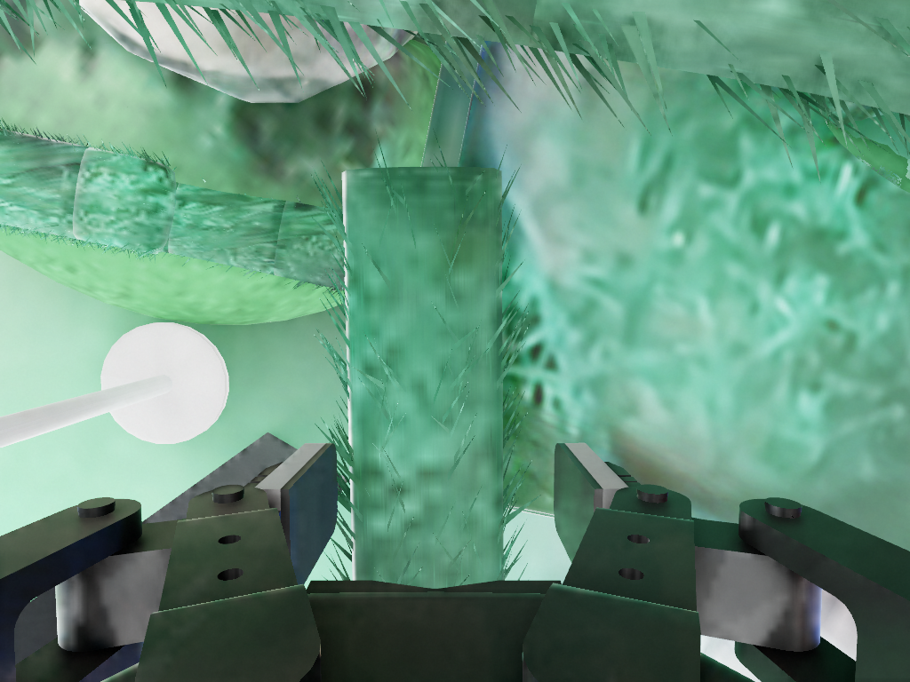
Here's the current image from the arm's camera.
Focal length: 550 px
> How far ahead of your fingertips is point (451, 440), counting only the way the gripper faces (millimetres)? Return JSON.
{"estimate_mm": 17}
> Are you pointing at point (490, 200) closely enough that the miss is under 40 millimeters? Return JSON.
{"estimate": false}
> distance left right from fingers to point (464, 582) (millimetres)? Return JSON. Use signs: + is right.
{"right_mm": 5}
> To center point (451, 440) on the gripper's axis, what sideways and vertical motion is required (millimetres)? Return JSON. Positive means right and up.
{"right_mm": 2, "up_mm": 7}
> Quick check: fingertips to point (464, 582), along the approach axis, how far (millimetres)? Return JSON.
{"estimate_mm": 18}
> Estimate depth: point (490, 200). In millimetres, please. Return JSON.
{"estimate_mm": 147}
